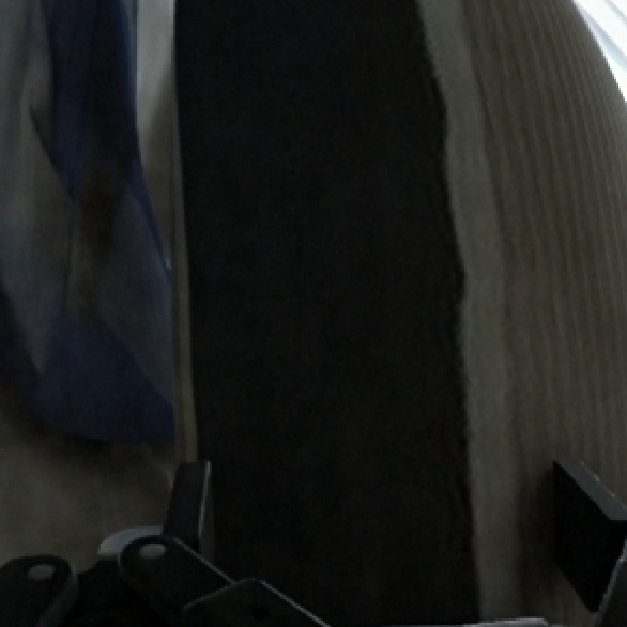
How far is point <347, 95> from where the picture was taken? Reply in plain English. -> The camera is separated from point <347, 95> by 17.6 cm.
How far is point <606, 330> from where the picture was taken? Reply in plain English. -> The camera is separated from point <606, 330> by 17.0 cm.
How far is point <48, 366> from where the picture was taken? Reply in plain English. -> The camera is separated from point <48, 366> by 19.9 cm.
